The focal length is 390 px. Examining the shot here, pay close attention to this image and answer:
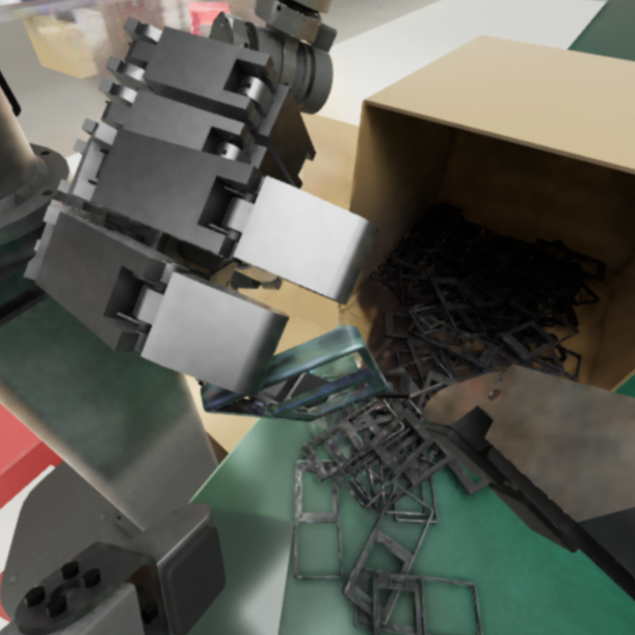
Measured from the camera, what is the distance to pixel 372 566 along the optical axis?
41.9 cm

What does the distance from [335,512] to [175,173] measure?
1.442 feet

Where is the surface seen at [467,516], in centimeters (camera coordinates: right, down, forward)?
(17.7, 23.5, 45.9)

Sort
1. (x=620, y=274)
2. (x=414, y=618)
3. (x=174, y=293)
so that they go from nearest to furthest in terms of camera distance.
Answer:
(x=174, y=293) → (x=414, y=618) → (x=620, y=274)

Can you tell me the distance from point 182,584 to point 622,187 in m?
0.865

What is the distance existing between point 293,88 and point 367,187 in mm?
155

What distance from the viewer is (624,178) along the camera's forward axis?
0.677m

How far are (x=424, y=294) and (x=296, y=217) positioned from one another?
2.025 feet

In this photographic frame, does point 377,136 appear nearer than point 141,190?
No

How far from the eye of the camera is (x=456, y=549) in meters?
0.435

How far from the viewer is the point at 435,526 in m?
0.450

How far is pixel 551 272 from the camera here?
69.4cm

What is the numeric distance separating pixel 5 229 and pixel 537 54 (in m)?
0.716

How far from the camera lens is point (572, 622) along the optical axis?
0.395 meters

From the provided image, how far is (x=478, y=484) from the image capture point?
1.533 ft

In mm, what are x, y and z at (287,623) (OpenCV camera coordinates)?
(-30, 305, 383)

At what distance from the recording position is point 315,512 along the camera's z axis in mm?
453

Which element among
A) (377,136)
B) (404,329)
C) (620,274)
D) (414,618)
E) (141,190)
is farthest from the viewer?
(620,274)

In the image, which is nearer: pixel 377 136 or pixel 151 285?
pixel 151 285

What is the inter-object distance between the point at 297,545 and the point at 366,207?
450 mm

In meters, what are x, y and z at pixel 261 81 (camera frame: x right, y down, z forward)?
(-0.024, -0.099, 0.164)

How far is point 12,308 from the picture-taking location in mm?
255

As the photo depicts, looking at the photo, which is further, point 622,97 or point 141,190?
point 622,97
